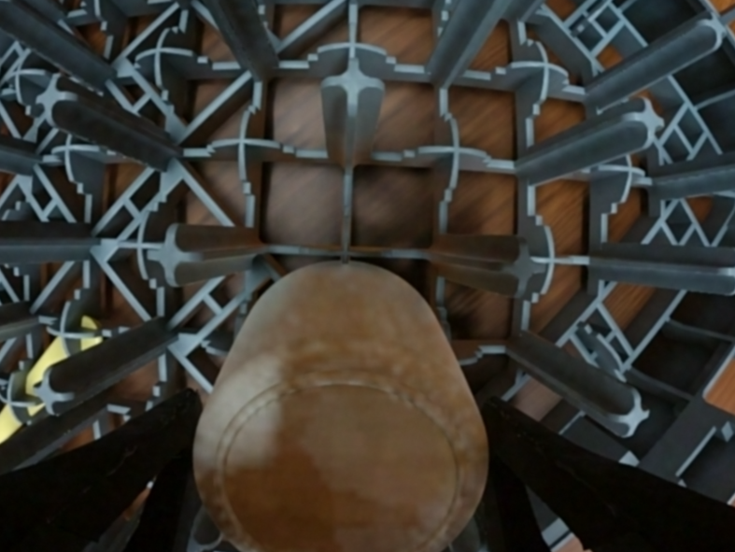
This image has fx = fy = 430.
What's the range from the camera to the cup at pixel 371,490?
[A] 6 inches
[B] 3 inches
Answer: [B]
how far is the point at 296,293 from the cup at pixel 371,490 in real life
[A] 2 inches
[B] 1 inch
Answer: [A]
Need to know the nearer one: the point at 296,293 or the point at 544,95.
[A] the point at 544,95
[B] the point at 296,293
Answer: [B]
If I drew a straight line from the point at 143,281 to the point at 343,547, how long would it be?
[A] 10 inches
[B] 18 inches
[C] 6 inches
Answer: [C]
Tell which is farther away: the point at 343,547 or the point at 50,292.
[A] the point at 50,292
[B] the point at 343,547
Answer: [A]
